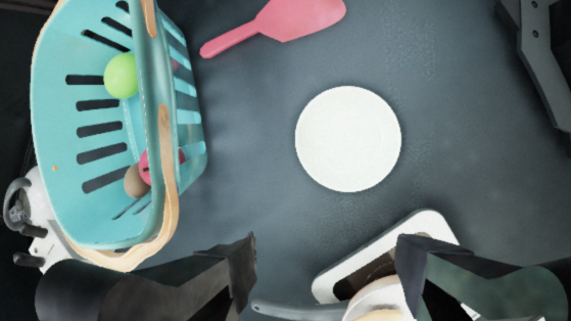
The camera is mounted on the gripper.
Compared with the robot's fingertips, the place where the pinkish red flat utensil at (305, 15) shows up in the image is higher.
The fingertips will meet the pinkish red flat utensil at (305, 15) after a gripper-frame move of 1.0cm to the left, 17.2cm up and 14.9cm forward.
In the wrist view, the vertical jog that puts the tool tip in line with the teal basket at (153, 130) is 5.4cm up.
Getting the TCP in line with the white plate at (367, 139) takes 4.8cm to the right and 4.8cm up.
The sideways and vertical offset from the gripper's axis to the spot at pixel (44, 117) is 29.1cm to the left and 8.8cm up.
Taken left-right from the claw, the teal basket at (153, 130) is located 10.4cm to the left.
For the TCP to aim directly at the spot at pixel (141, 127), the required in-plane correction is 21.5cm to the left and 7.1cm up.
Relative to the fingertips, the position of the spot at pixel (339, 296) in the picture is lower.
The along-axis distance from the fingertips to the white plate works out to 15.1cm.
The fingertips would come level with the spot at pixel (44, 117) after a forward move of 8.8cm.
